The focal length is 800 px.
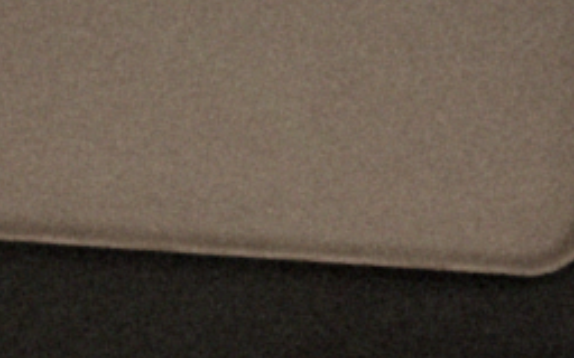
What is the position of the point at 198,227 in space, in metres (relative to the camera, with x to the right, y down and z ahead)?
(-0.043, 0.025, 0.401)

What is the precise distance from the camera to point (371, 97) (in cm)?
39.4

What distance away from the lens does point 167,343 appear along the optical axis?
0.41 m

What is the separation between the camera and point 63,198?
0.41 m

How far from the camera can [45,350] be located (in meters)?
0.41

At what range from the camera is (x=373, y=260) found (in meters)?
0.38

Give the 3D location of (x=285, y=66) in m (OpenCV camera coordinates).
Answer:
(0.000, -0.054, 0.397)

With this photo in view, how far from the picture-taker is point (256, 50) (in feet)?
1.31

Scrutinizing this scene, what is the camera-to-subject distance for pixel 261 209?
0.40 meters

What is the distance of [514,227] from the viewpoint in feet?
1.27

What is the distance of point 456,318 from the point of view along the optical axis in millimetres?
394
